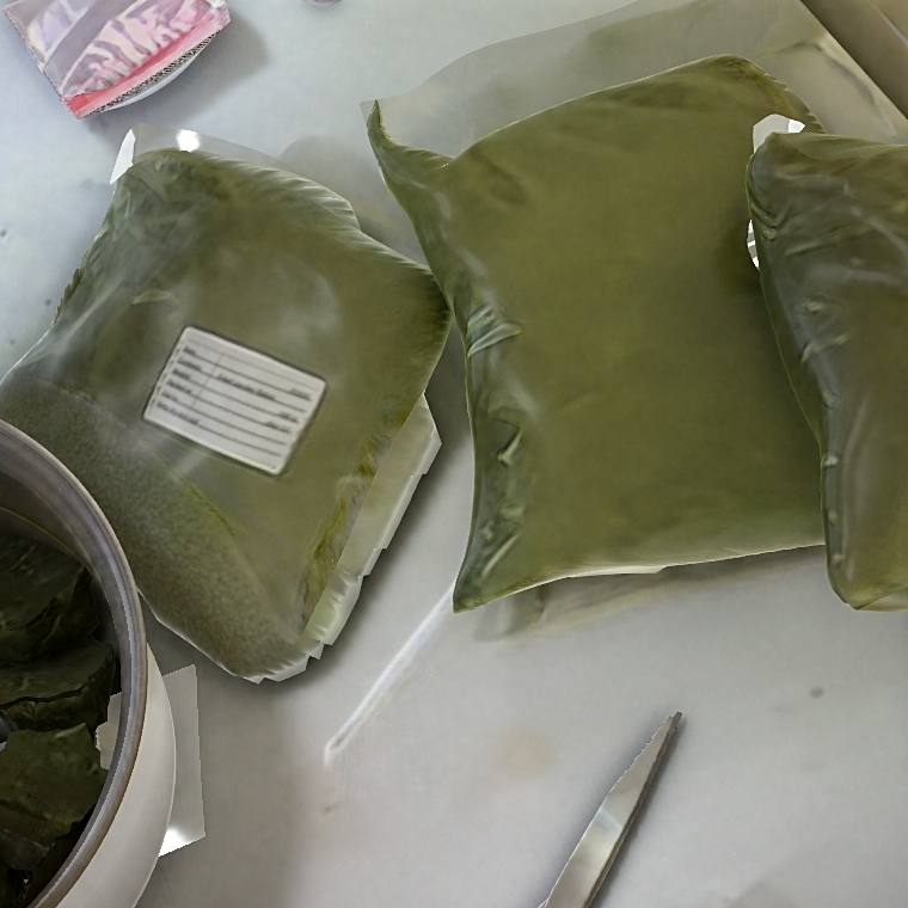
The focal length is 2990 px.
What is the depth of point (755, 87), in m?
1.18
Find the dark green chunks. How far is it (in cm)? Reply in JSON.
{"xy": [13, 817], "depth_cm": 113.2}
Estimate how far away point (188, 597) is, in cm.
114.0
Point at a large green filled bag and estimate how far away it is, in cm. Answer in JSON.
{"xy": [229, 399], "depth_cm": 113.8}
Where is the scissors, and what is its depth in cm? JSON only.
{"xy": [618, 815], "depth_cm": 110.9}
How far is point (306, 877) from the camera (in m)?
1.14
